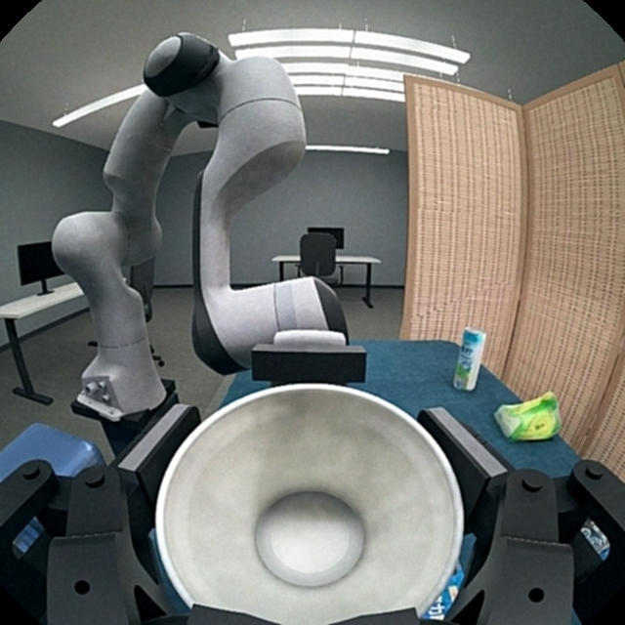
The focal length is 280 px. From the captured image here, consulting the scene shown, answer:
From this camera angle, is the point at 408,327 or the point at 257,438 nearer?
the point at 257,438

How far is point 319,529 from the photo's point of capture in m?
0.10

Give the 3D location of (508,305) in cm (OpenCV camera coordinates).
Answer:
(76.0, -2.8, 92.6)

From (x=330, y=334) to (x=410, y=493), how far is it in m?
0.18

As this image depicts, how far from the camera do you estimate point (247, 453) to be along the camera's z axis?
84 mm

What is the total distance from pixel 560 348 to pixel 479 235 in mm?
485

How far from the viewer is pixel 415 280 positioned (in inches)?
36.29

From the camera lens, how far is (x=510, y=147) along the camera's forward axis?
0.77m

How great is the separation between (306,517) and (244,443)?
6.4 cm

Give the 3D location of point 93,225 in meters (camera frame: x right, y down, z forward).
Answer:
(-0.349, -0.139, 0.345)

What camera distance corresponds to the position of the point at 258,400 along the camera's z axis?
0.08 meters

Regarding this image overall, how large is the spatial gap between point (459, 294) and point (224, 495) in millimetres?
1020

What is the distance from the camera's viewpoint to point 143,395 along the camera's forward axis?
0.48 m

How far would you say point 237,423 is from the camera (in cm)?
7.5

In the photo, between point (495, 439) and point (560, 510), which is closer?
point (560, 510)

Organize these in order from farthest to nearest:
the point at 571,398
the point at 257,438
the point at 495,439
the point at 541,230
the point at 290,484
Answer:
1. the point at 541,230
2. the point at 571,398
3. the point at 495,439
4. the point at 290,484
5. the point at 257,438

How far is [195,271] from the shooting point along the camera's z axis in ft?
0.99
